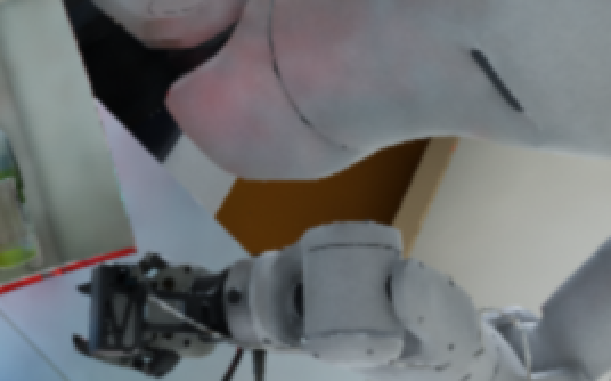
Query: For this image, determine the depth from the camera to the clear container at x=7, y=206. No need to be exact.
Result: 1.2 m
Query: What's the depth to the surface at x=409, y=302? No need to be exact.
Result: 1.0 m
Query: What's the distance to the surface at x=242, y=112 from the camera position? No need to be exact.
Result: 1.3 m
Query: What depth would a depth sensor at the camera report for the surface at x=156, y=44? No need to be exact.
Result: 1.4 m
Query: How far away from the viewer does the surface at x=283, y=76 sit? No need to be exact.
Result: 1.3 m
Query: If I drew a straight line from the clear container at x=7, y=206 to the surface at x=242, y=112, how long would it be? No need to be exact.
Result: 0.3 m
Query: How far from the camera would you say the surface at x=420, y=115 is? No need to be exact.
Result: 1.2 m
